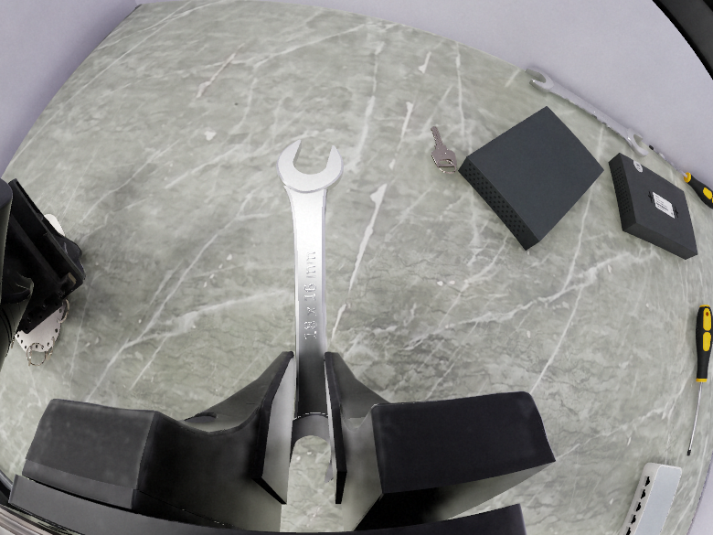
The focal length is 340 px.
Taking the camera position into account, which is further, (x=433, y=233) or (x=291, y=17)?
(x=291, y=17)

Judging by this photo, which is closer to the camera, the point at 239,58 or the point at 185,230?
the point at 185,230

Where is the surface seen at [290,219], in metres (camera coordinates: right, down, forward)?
(-0.055, -0.041, 0.277)

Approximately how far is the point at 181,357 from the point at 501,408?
259 millimetres

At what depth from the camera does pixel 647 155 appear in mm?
369

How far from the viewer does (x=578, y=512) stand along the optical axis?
21.9 cm

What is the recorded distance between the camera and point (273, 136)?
0.301m

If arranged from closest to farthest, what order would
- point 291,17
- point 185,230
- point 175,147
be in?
1. point 185,230
2. point 175,147
3. point 291,17

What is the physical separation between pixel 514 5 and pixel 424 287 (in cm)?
37.4

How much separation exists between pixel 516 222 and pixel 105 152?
1.397 ft

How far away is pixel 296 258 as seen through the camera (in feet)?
0.518

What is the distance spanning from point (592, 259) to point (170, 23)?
24.95 inches

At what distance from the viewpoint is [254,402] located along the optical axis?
3.20 inches

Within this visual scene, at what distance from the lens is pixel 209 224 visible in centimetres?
27.0

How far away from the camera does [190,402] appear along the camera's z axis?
0.225 metres

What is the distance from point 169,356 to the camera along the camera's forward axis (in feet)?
0.768

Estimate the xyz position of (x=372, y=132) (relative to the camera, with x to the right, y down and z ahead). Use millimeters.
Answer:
(17, -132, 312)
